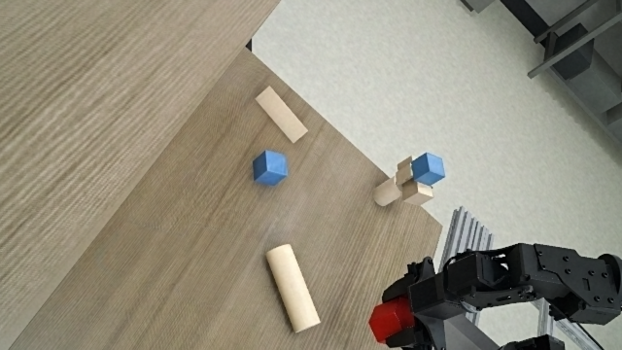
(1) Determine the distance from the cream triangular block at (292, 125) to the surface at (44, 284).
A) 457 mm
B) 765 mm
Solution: A
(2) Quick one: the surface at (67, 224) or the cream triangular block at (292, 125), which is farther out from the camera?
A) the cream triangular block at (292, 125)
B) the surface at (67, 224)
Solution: A
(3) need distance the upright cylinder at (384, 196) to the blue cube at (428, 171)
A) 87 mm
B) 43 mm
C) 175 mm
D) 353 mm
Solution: A
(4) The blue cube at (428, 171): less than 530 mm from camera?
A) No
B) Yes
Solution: A
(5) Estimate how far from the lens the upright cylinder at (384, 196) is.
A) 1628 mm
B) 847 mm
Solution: B
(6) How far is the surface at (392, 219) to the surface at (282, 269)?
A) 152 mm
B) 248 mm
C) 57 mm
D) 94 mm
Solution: B
